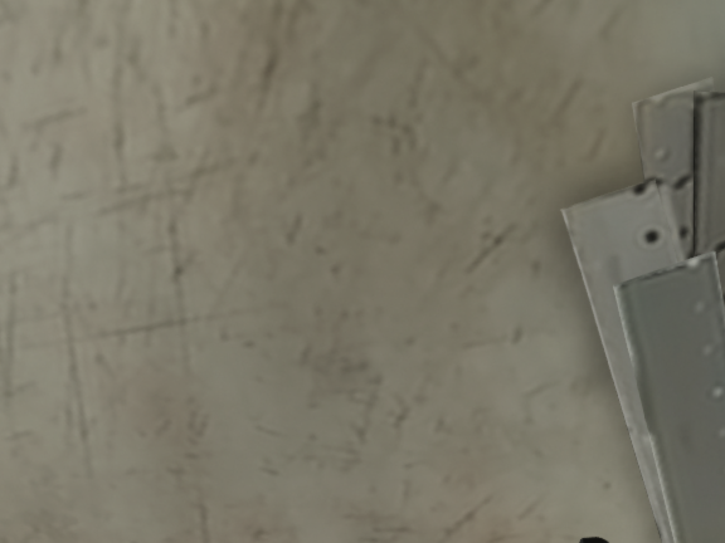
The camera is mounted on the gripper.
Distance of the grey metal strip at 675,350 from the lens? (in cm) Roughly is fine.

12

How far is the surface at 339,135 from where the picture was taken? (in cm) Roughly is fine.

11

Compare the surface at 723,155 with the surface at 606,425: which one is closer to the camera?

surface at 723,155

What's the camera's distance to the surface at 208,468? (in cm) Roughly is fine.

13

If you measured straight from the grey metal strip at 675,350 to the surface at 339,135 with a ruler, what would you get? (in cm) Roughly is fine.

6

For my depth test, please say which of the surface at 332,490 and the surface at 361,96 is the farther object.

surface at 332,490

